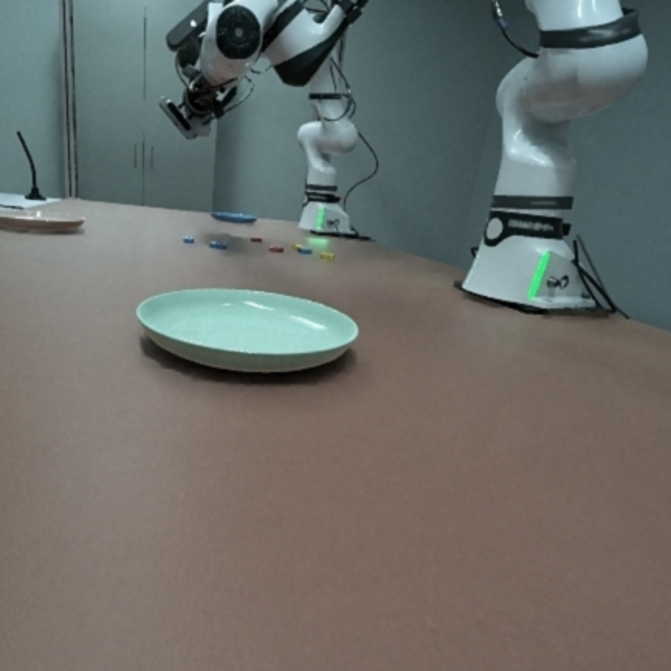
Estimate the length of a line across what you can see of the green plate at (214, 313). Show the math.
Real size ≈ 18.3 cm
Edge pixels: (142, 325), (357, 336)
Size in the image = √((357 - 142)² + (336 - 325)²) = 215 px
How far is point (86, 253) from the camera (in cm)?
76.1
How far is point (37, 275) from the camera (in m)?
0.572
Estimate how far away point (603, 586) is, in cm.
17.9
